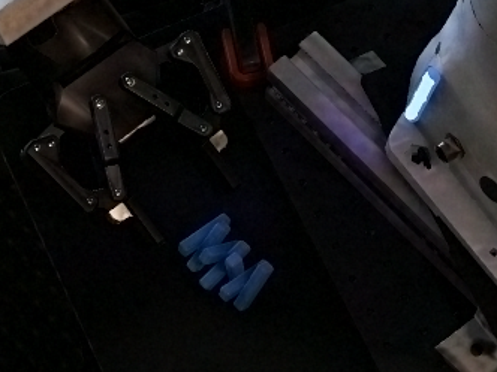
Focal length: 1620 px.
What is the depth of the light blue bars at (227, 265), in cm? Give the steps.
True size ~ 5.8 cm
Edge pixels: (197, 231), (255, 297)
Size in pixels = sqrt((255 - 197)**2 + (297 - 231)**2) = 88 px
Distance = focal length * true size / size in pixels = 1620 * 5.8 / 88 = 106.8 cm
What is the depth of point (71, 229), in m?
1.088
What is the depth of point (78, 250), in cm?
108.3
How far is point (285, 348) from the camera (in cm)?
105.9
